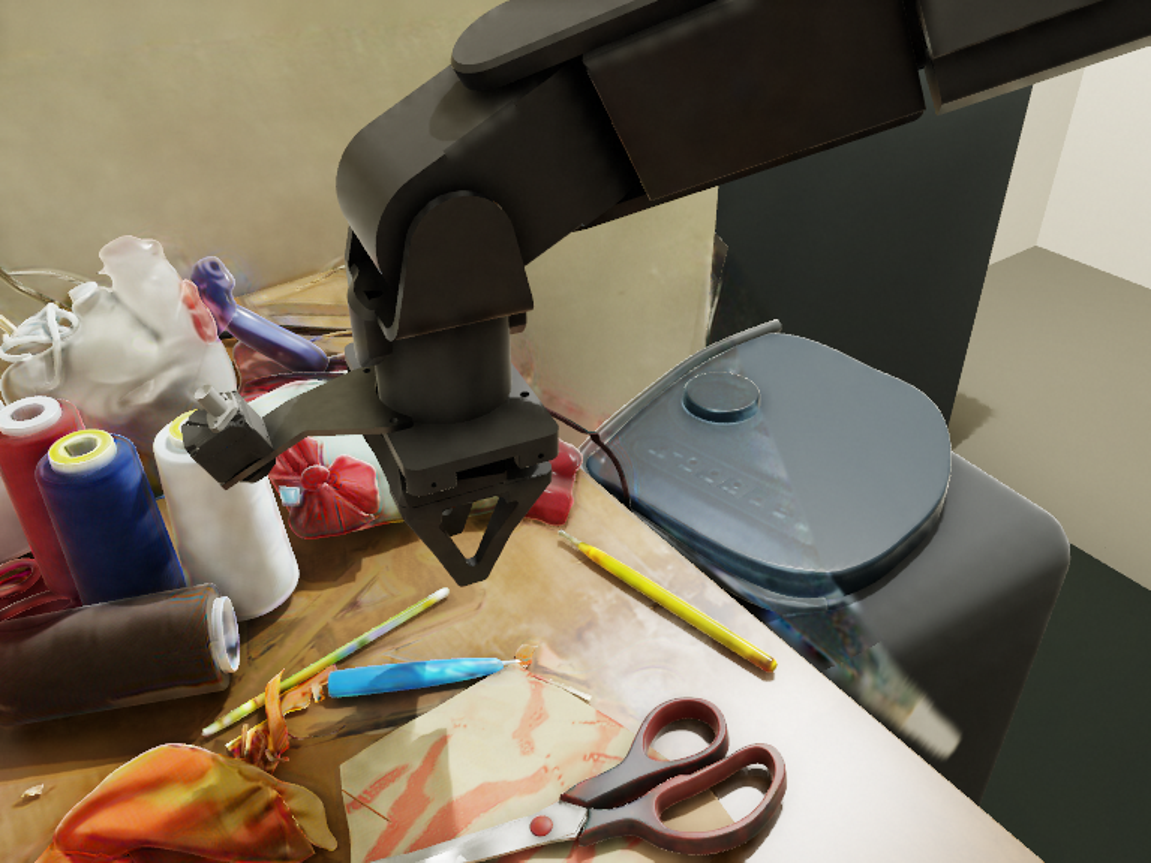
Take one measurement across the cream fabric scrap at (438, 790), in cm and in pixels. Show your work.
Actual size ≈ 12.5 cm
Edge pixels: (350, 849), (578, 699)
Size in pixels = √((578 − 350)² + (849 − 699)²) = 273 px
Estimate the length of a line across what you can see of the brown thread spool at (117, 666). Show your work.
Actual size ≈ 5.1 cm
Edge pixels: (106, 602), (124, 706)
Size in pixels = √((124 − 106)² + (706 − 602)²) = 106 px
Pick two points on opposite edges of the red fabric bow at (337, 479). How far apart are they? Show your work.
Actual size ≈ 5.4 cm
Edge pixels: (283, 504), (371, 465)
Size in pixels = √((371 − 283)² + (504 − 465)²) = 96 px
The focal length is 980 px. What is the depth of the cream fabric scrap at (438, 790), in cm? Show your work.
Distance = focal length × actual size ÷ size in pixels = 980 × 12.5 ÷ 273 = 44.9 cm
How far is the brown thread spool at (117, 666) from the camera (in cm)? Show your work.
Distance = focal length × actual size ÷ size in pixels = 980 × 5.1 ÷ 106 = 47.2 cm
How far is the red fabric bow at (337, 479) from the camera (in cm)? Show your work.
Distance = focal length × actual size ÷ size in pixels = 980 × 5.4 ÷ 96 = 55.1 cm
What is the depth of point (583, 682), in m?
0.498
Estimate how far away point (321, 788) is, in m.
0.450
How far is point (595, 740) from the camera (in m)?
0.468
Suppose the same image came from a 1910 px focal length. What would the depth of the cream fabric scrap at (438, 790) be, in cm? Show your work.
Distance = focal length × actual size ÷ size in pixels = 1910 × 12.5 ÷ 273 = 87.5 cm
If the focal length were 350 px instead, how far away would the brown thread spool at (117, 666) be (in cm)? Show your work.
Distance = focal length × actual size ÷ size in pixels = 350 × 5.1 ÷ 106 = 16.8 cm
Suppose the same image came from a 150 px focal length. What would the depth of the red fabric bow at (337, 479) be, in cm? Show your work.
Distance = focal length × actual size ÷ size in pixels = 150 × 5.4 ÷ 96 = 8.4 cm
